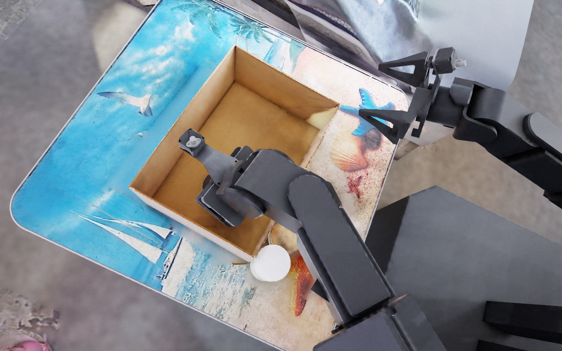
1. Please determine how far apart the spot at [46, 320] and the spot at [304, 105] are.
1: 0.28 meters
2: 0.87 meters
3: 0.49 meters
2: 0.87 meters
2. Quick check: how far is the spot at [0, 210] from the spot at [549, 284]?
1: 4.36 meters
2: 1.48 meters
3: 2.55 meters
2: 1.48 meters
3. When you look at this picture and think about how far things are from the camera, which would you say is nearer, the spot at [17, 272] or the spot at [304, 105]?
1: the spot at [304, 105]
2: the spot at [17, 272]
1: the spot at [304, 105]
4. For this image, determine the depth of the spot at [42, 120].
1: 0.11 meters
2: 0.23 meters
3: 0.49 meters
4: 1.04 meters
4: 1.04 meters
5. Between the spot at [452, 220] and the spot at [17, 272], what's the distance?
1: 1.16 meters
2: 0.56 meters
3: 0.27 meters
1: 1.16 meters
